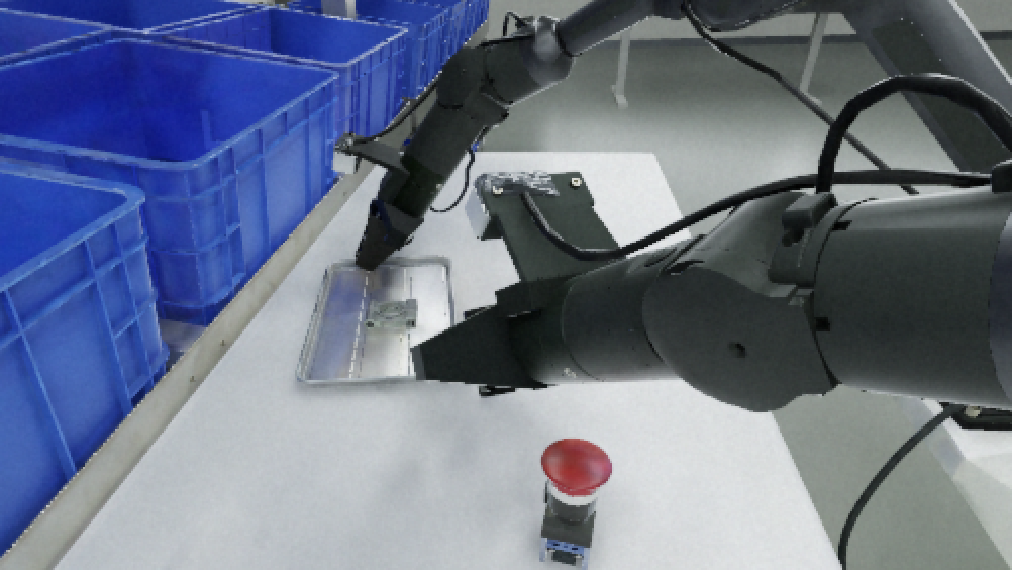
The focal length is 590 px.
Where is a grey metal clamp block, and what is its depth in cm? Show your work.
Pixel: (374, 308)
Endpoints: (366, 314), (418, 314)
Size in pixels = 418 - 366 = 52 px
Real size ≈ 5.2 cm
Distance from the camera = focal length · real size / size in pixels = 590 · 5.2 / 52 = 59.0 cm
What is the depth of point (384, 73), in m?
1.078
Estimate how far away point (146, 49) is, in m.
0.822
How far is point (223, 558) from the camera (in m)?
0.374
